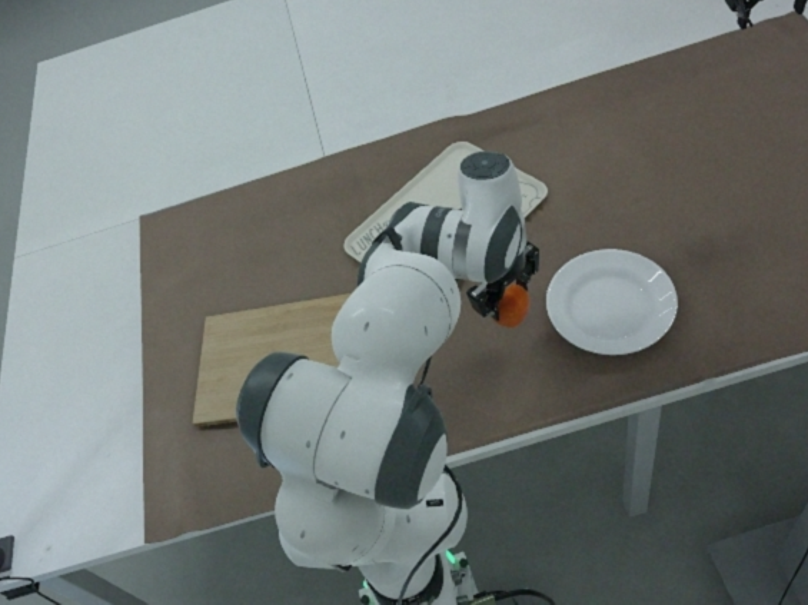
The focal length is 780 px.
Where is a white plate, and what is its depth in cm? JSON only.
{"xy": [597, 313], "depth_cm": 141.8}
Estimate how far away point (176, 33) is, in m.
2.27
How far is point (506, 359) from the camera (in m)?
1.41
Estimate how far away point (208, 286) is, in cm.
166.8
